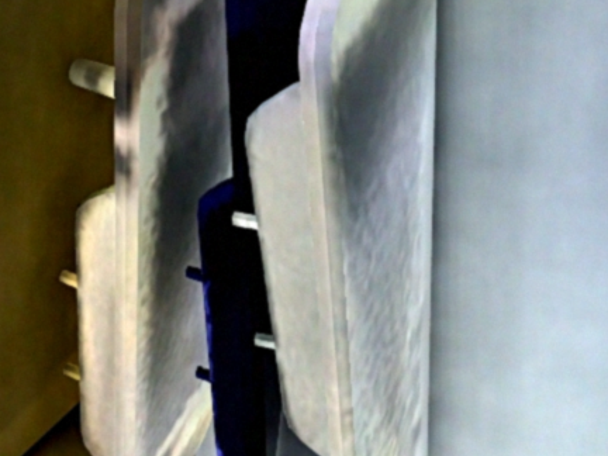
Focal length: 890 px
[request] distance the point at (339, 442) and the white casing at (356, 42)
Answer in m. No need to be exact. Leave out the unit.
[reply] 0.05
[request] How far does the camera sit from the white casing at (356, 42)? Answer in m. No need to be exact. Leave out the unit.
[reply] 0.10
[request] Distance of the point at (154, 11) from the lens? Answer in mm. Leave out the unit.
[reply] 104
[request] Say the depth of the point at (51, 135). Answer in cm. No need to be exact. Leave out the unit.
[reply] 12
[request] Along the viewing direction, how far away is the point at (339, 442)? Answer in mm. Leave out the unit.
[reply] 115
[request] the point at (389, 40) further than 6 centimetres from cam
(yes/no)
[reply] Yes.
